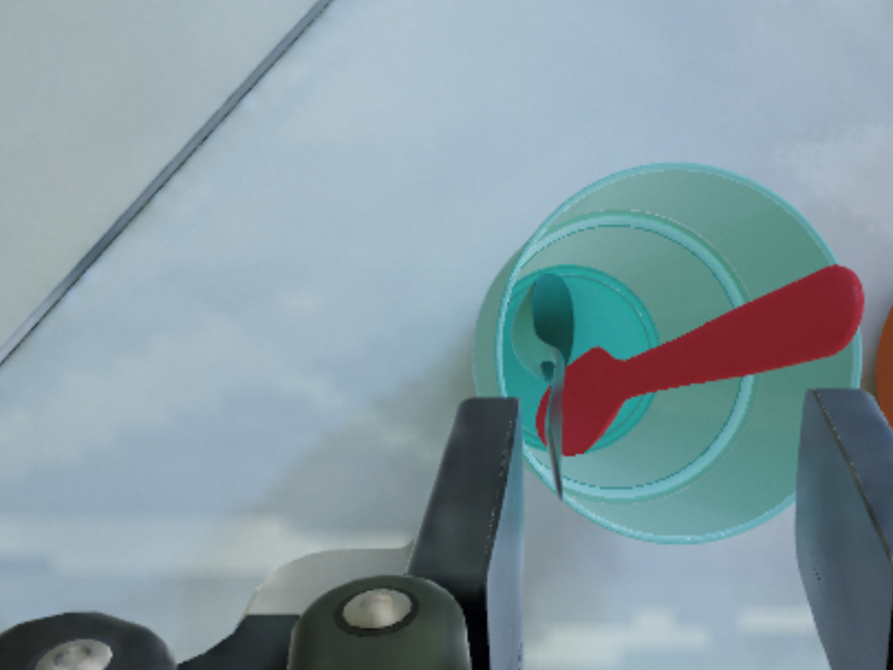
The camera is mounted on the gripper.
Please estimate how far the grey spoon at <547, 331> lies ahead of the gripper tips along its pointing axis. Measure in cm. 23.2 centimetres
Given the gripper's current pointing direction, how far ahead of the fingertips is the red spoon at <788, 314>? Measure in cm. 13.3 centimetres
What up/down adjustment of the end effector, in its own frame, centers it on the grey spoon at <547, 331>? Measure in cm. 7.2 centimetres down
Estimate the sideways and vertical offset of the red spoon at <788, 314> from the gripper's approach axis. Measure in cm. 3.9 centimetres right, then 3.0 centimetres down
